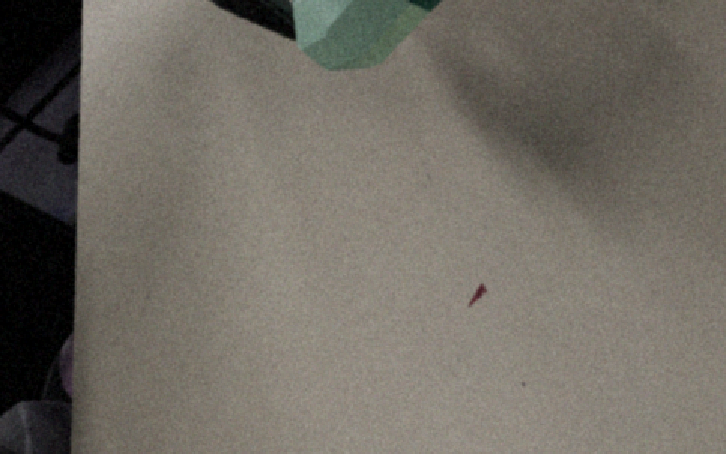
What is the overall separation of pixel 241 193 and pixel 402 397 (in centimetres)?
12.7

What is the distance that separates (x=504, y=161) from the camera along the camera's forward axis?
214mm

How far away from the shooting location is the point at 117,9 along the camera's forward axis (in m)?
0.502

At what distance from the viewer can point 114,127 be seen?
0.409m

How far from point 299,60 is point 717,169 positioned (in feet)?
0.626

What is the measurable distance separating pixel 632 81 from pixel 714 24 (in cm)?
2.5

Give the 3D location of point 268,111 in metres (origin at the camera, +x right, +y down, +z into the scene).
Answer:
(-0.040, -0.049, 0.312)

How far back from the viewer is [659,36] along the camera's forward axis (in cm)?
19.8

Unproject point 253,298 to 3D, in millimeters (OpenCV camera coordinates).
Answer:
(-38, 24, 261)

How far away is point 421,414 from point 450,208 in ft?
0.197

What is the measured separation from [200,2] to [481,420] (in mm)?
316

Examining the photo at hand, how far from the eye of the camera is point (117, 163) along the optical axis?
384 millimetres

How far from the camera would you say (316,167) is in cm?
27.2

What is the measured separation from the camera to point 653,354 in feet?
0.532

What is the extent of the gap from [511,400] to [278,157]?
0.486 ft

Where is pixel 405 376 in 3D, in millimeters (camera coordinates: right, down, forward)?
(12, 40, 203)

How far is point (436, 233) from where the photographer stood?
21.9 centimetres

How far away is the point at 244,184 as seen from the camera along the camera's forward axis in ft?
0.978
